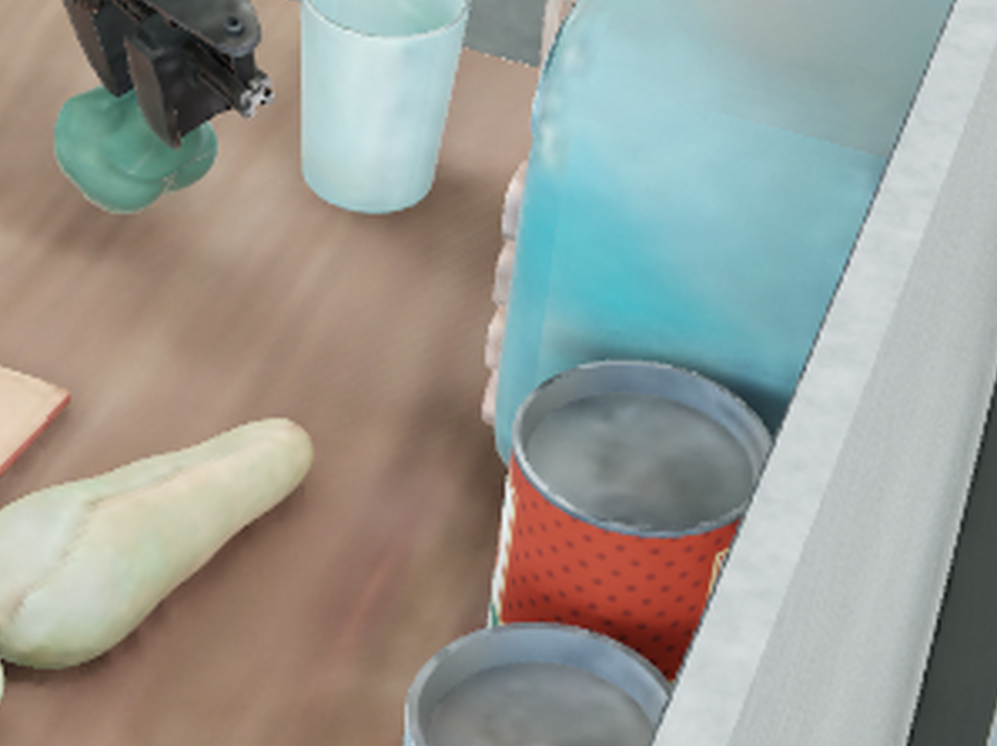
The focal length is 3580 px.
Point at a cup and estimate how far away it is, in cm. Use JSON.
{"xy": [386, 108], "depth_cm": 106.7}
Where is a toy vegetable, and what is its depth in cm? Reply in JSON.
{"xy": [31, 603], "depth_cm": 89.6}
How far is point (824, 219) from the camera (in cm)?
91.0
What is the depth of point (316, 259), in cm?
107.3
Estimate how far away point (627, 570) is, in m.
0.883
